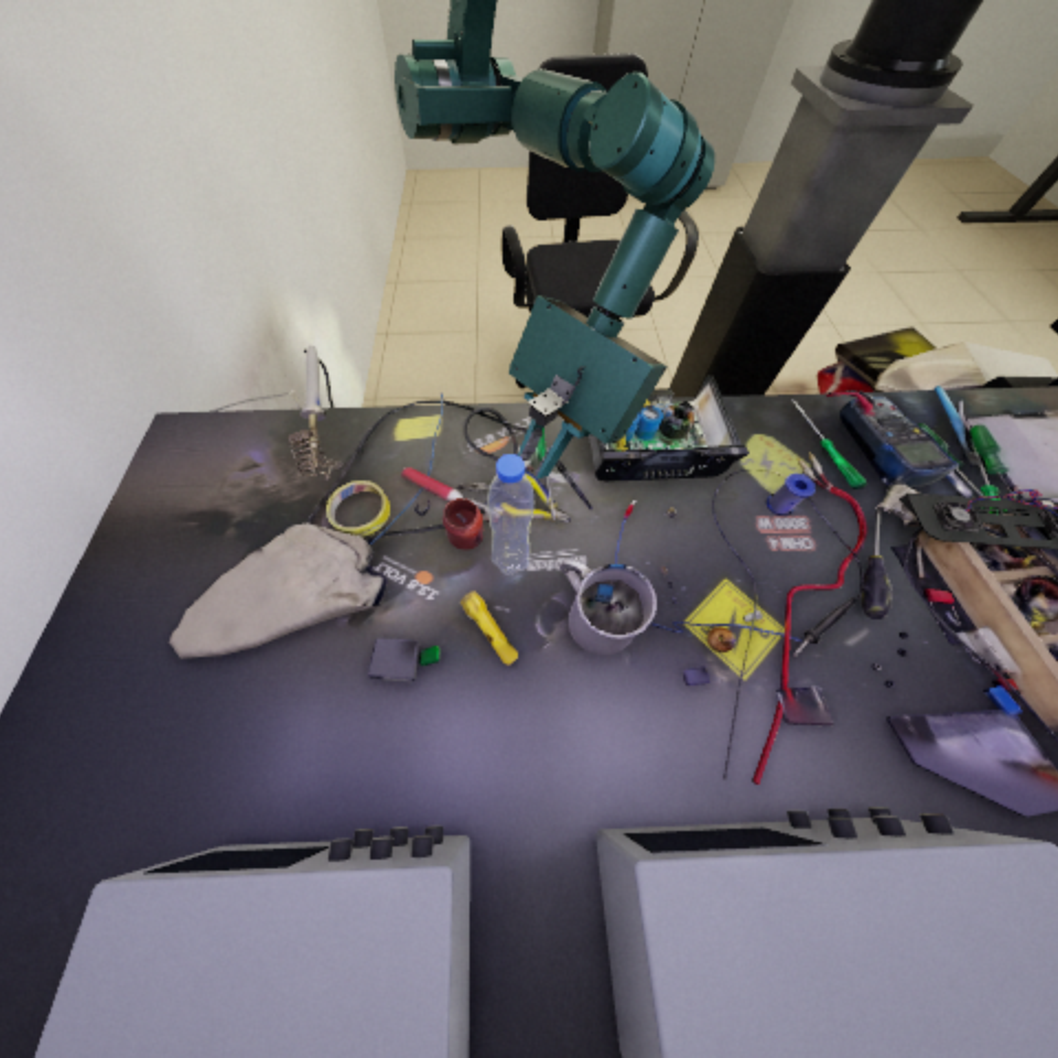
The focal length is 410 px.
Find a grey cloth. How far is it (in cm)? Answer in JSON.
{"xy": [311, 585], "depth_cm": 54.6}
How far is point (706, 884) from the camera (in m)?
0.290
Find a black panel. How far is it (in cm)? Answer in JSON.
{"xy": [959, 527], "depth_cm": 54.5}
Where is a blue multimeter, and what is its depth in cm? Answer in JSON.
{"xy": [913, 457], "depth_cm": 62.2}
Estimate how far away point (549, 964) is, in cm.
38.6
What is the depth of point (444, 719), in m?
0.488
